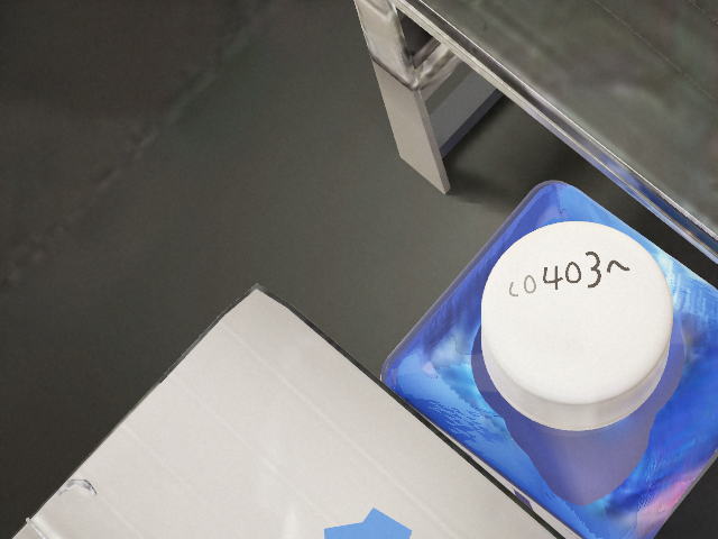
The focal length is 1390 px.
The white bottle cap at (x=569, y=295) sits 28.3 centimetres from the camera.
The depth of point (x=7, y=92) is 52.6 centimetres.
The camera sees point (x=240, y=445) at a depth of 31.6 centimetres.
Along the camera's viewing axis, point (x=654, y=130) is 32.7 centimetres out.
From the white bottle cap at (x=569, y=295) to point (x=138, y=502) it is 10.9 centimetres.
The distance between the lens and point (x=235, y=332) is 32.4 centimetres.
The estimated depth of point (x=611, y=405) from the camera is 28.4 centimetres.
